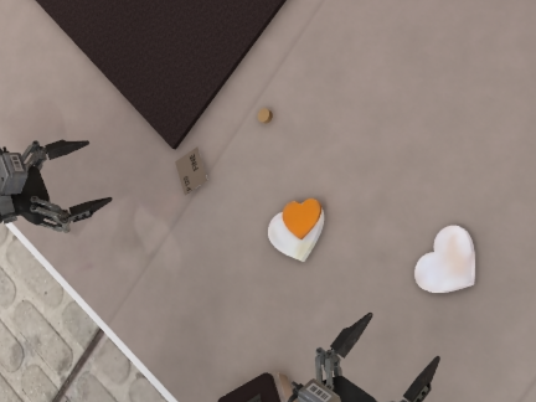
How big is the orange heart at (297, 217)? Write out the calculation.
Actual size ≈ 5.5 cm
Endpoints: (287, 228), (316, 200)
Size in the image = √((316 − 287)² + (228 − 200)²) = 40 px
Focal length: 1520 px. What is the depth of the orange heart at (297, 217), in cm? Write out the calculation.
Distance from the camera = focal length × actual size / size in the image = 1520 × 5.5 / 40 = 209.0 cm
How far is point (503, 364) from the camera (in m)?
1.805
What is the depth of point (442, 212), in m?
1.910
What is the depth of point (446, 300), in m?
1.875
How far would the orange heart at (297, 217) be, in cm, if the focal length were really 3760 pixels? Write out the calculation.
Distance from the camera = focal length × actual size / size in the image = 3760 × 5.5 / 40 = 517.0 cm
